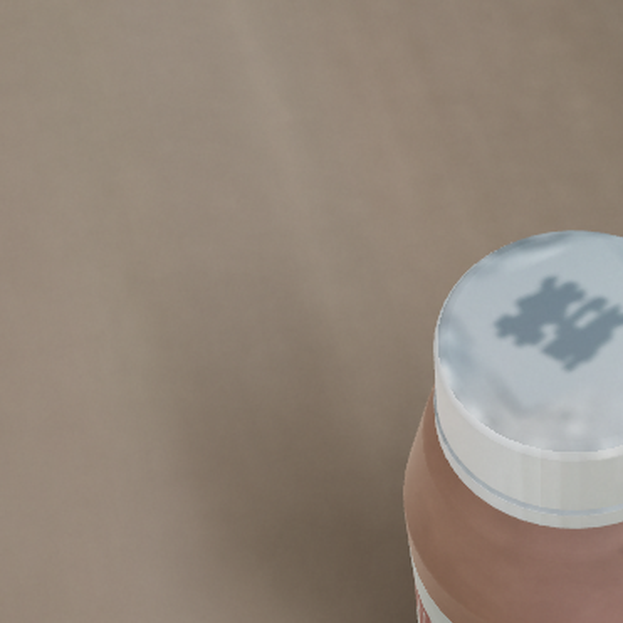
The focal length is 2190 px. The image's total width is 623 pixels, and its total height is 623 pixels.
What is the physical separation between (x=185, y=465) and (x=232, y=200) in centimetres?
6.9

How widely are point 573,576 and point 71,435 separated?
16.4 centimetres

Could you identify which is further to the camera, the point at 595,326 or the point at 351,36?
the point at 351,36

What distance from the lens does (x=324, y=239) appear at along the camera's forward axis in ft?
1.549

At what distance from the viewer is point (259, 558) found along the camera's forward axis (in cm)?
42.7

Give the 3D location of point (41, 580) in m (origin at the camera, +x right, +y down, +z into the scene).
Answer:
(-0.053, 0.052, 0.429)

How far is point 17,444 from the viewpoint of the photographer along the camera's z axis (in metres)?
0.448

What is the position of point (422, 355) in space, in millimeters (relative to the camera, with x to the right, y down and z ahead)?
(23, 9, 451)

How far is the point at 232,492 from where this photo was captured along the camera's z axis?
436 millimetres

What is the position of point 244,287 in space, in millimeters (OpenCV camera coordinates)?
(-14, -5, 466)

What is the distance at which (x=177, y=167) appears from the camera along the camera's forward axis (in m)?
0.489

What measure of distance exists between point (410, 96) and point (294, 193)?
37 mm

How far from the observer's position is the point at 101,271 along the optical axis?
47.3 centimetres

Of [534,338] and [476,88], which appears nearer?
[534,338]

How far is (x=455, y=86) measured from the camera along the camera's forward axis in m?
0.495

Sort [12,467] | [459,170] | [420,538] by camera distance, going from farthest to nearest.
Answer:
[459,170] > [12,467] > [420,538]

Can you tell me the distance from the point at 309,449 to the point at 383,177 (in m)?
0.072

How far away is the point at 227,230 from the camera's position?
0.476 metres

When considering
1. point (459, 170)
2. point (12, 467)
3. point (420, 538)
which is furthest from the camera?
point (459, 170)

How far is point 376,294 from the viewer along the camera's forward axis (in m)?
0.462

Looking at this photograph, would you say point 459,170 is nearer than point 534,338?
No

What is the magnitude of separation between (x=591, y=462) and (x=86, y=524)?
6.65 inches
